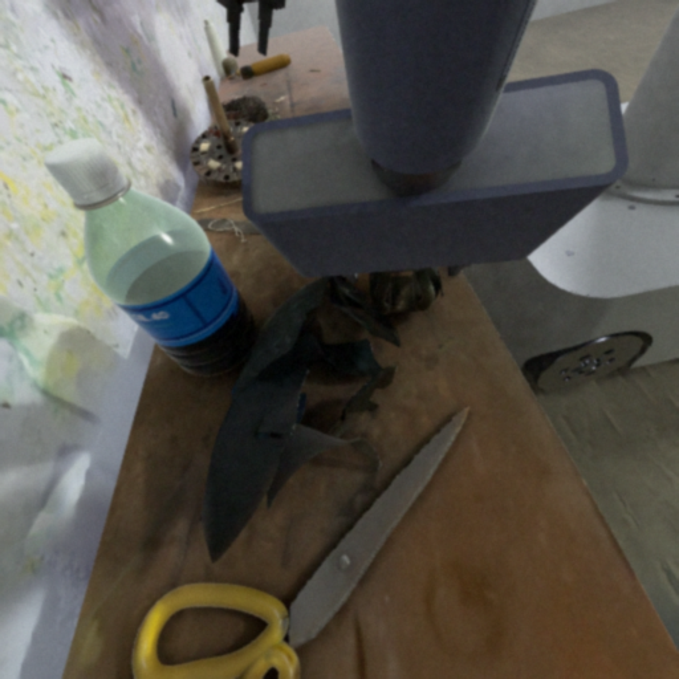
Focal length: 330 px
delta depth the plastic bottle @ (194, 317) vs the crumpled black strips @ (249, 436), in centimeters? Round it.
by 4 cm
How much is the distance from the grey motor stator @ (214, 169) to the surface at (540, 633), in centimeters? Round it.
I'd say 59 cm.
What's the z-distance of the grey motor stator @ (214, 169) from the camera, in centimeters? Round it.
I'd say 49 cm.
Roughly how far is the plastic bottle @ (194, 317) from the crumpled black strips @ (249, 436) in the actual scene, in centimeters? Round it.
Around 10 cm, point to point.
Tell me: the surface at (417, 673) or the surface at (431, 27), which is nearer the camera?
Closer: the surface at (431, 27)
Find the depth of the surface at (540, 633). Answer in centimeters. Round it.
About 17 cm.
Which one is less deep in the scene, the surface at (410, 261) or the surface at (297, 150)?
The surface at (297, 150), I think.
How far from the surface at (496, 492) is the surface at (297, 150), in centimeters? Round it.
~22 cm
